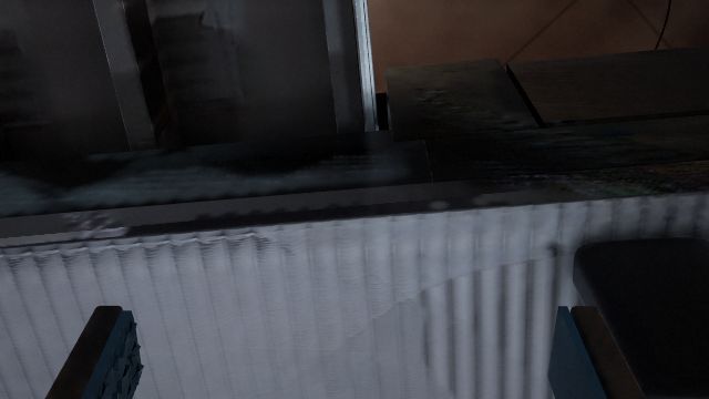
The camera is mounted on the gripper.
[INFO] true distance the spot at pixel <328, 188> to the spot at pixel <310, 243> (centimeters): 3.1
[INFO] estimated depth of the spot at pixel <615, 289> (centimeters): 24.7
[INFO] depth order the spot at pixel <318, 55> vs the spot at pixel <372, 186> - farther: spot at pixel <318, 55>
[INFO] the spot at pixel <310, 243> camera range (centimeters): 27.8
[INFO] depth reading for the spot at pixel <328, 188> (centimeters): 30.0
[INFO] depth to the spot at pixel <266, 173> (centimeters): 31.9
